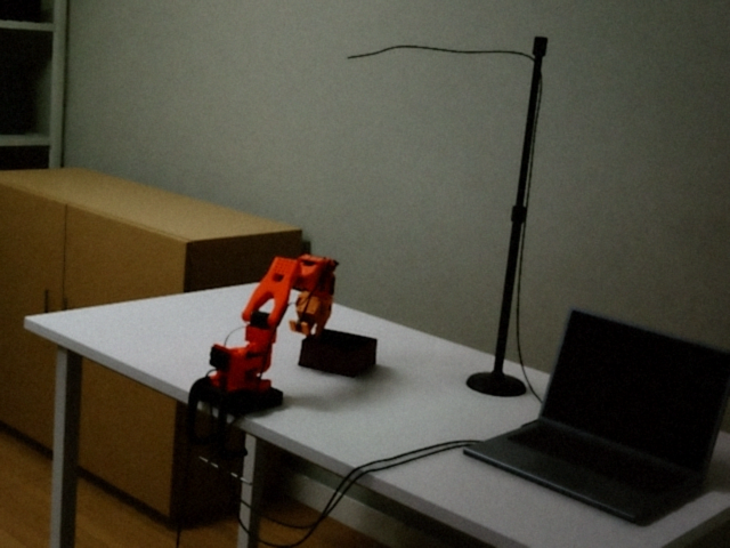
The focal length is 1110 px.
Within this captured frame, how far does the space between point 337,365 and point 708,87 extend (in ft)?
3.243

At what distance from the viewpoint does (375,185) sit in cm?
301.4

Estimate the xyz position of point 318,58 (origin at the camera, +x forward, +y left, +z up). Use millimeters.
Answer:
(3107, 129, 599)

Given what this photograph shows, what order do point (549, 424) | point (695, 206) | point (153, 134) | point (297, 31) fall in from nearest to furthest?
point (549, 424) < point (695, 206) < point (297, 31) < point (153, 134)

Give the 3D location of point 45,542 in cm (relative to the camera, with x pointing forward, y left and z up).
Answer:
(293.1, 84.1, -70.6)

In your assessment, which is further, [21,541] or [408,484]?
[21,541]

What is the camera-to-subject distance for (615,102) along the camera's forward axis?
98.73 inches

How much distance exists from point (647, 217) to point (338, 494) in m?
1.272

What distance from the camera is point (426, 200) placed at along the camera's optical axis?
2902 mm

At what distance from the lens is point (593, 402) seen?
1924 millimetres

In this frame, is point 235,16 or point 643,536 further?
point 235,16

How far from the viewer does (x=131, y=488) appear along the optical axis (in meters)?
3.144

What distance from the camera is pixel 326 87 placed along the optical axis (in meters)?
3.098

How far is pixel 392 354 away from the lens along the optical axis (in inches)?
92.15

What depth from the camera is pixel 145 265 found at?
9.828ft

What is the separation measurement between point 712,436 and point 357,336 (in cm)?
75.5

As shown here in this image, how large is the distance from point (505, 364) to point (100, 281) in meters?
1.320
